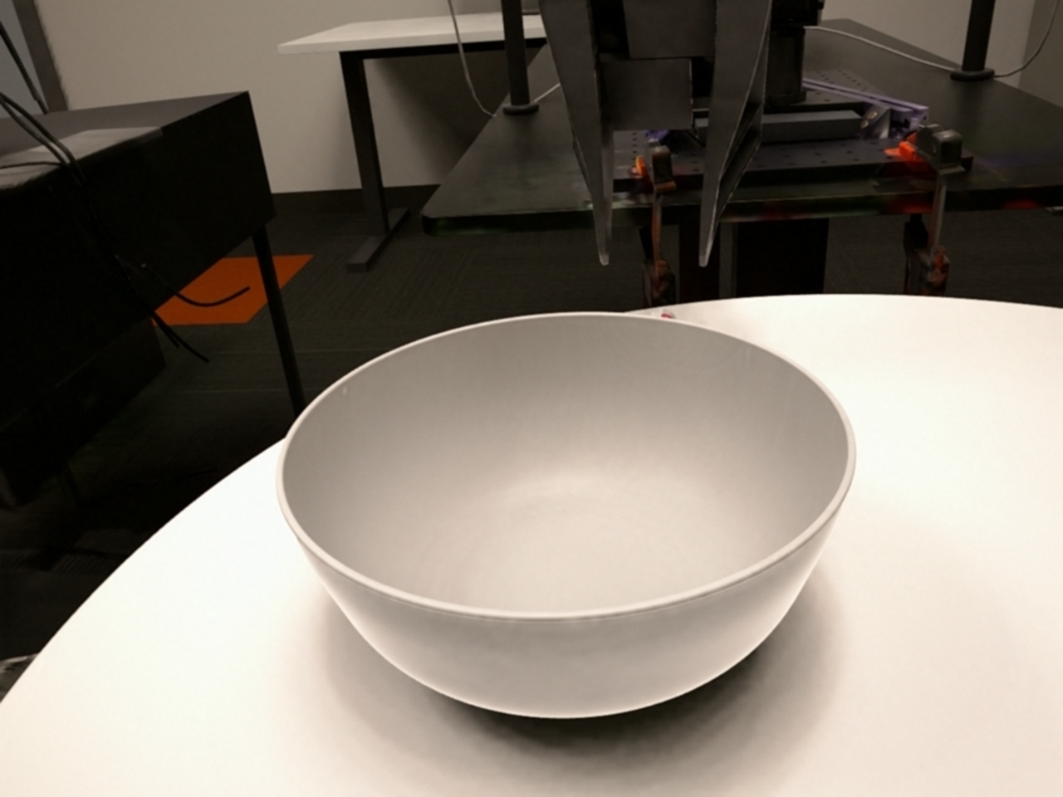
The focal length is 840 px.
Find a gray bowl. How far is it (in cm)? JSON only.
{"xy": [614, 481], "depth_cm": 33.0}
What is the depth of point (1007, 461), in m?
0.34
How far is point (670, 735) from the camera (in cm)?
23.5
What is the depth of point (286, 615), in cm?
29.0
